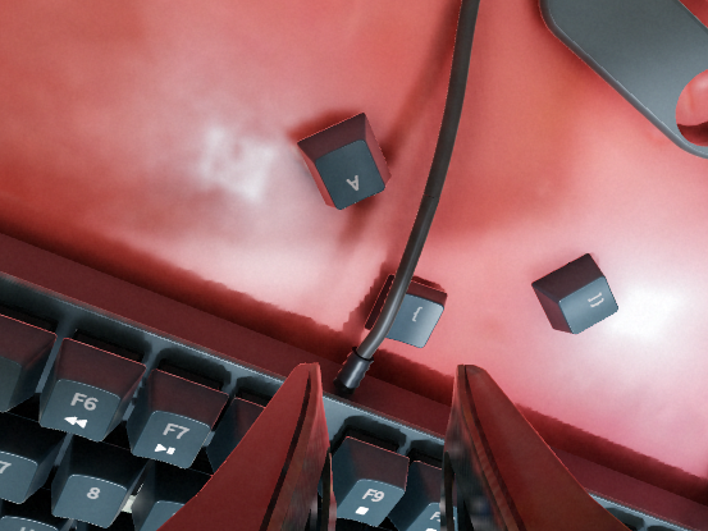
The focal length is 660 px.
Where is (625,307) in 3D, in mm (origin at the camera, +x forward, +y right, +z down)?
(189, 79, 12)

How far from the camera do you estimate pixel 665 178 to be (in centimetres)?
17.3

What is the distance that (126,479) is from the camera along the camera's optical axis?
0.15 m

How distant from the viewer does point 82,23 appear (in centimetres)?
14.4

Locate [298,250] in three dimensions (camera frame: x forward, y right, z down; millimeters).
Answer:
(171, -14, -4)

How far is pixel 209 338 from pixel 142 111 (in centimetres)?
5.5

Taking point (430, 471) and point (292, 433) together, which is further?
point (430, 471)

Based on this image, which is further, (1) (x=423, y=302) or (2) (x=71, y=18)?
(1) (x=423, y=302)

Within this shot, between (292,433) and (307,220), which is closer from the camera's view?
(292,433)

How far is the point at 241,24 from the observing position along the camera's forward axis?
0.482ft

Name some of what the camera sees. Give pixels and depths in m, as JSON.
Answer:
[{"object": "loose black keycap", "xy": [345, 179], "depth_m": 0.155}, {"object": "dark grey keycap puller", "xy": [607, 27], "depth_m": 0.148}, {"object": "black keyboard cable", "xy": [418, 237], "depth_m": 0.155}]

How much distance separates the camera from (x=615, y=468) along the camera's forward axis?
0.22 metres

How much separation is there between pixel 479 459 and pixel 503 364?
0.423ft

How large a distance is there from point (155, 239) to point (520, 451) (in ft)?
0.40

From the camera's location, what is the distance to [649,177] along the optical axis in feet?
0.56

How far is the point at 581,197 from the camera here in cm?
17.3

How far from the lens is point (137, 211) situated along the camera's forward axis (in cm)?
16.3

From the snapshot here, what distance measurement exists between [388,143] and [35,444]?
0.11 metres
